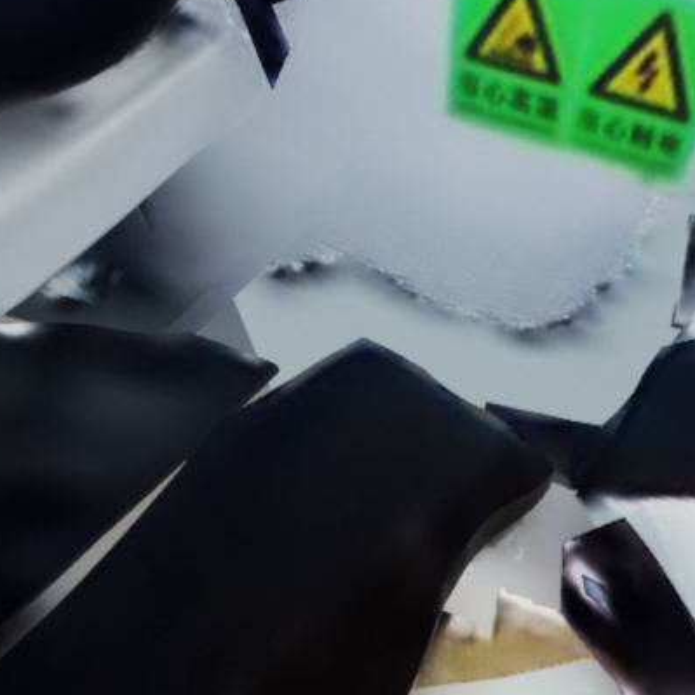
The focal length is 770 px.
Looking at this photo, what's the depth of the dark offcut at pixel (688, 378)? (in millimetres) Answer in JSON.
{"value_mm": 402}
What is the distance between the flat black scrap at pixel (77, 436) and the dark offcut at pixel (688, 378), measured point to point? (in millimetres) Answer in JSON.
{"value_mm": 324}
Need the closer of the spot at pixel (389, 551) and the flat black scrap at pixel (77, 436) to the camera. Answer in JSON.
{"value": "spot at pixel (389, 551)"}
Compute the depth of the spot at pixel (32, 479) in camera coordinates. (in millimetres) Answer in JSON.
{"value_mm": 401}
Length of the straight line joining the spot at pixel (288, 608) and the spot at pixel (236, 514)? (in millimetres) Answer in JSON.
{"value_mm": 48}
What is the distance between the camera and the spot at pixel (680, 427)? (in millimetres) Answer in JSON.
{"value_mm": 394}
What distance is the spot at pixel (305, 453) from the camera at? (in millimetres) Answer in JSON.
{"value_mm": 342}
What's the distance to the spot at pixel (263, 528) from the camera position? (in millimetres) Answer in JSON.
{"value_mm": 329}
